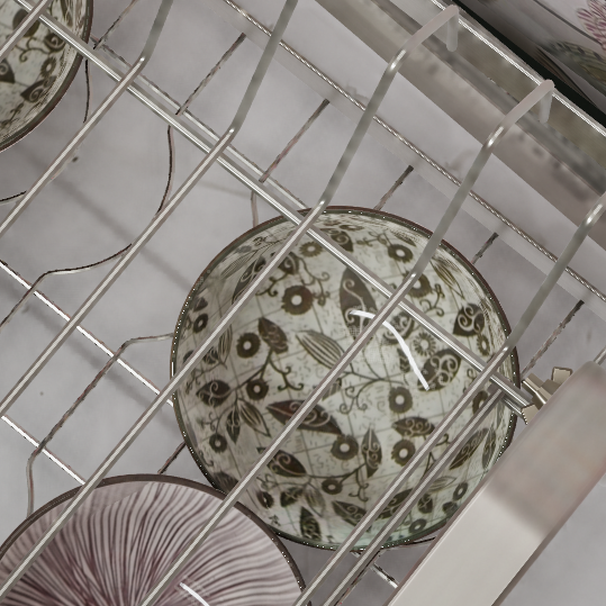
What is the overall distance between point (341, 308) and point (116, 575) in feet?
0.384

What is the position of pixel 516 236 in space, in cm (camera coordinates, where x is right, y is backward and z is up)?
(7.2, -101.1, 2.2)

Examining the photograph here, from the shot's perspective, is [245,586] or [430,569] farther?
[245,586]

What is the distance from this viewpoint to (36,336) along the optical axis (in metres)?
1.076

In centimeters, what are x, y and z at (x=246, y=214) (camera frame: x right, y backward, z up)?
(-2.0, -108.1, 3.2)

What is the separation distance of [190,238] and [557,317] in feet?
0.444

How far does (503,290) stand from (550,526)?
1.418 feet

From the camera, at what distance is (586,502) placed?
105.9cm

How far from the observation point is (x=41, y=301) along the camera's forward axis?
3.539ft

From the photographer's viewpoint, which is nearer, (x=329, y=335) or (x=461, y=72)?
(x=329, y=335)

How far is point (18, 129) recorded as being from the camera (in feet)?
3.239

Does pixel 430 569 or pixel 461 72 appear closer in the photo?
pixel 430 569

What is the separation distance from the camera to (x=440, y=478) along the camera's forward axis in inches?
38.95

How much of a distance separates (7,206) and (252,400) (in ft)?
0.449

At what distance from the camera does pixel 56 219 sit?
108.4 centimetres

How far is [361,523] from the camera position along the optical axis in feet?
2.365

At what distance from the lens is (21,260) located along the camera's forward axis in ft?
3.549
